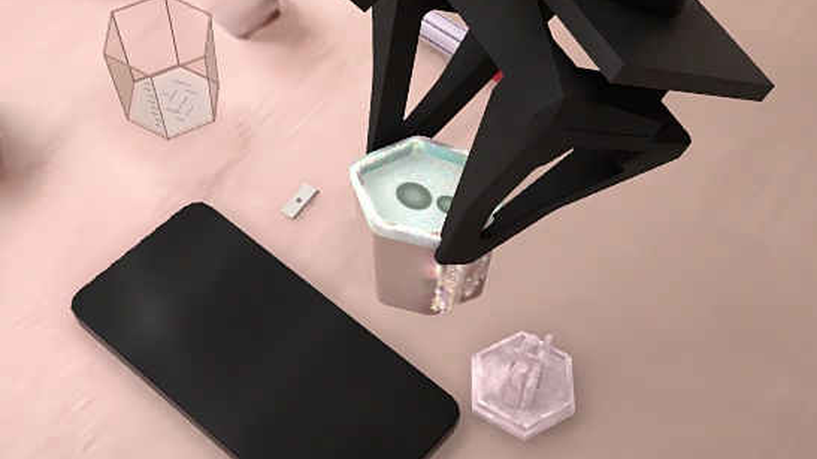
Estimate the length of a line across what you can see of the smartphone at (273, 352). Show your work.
Real size ≈ 7.2 cm
Edges: (203, 433), (324, 295)
Size in the image = √((324 − 203)² + (433 − 295)²) = 184 px
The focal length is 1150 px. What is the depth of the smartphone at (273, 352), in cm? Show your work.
Depth = focal length × real size ÷ size in the image = 1150 × 7.2 ÷ 184 = 45.0 cm
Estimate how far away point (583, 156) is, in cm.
33.8
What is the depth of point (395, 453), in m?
0.423
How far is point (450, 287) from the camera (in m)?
0.373
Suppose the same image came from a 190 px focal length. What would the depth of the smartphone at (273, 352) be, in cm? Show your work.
Depth = focal length × real size ÷ size in the image = 190 × 7.2 ÷ 184 = 7.4 cm
